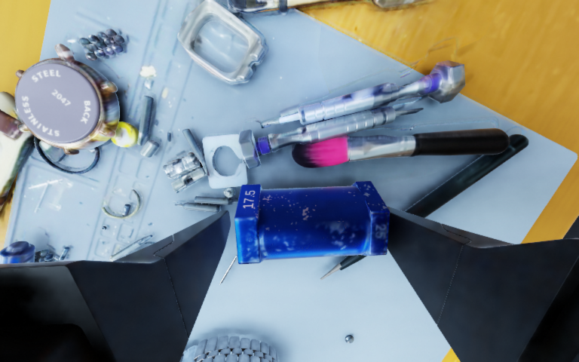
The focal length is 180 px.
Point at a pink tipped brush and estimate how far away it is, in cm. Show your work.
Position in the image: (431, 140)
Edges: (291, 154), (509, 138)
Apparent size = sqrt((509 - 291)^2 + (154 - 138)^2) = 219 px
Real size: about 12.1 cm
Distance from the camera = focal length * real size / apparent size = 180 * 12.1 / 219 = 9.9 cm
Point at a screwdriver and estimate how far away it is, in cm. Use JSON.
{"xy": [441, 88], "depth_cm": 10.1}
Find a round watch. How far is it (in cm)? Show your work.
Position in the image: (57, 118)
Edges: (38, 138), (93, 67)
Apparent size = sqrt((93 - 38)^2 + (138 - 67)^2) = 90 px
Real size: about 4.5 cm
Distance from the camera = focal length * real size / apparent size = 180 * 4.5 / 90 = 9.0 cm
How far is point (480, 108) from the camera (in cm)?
11.6
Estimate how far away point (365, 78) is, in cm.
11.0
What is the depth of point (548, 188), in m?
0.128
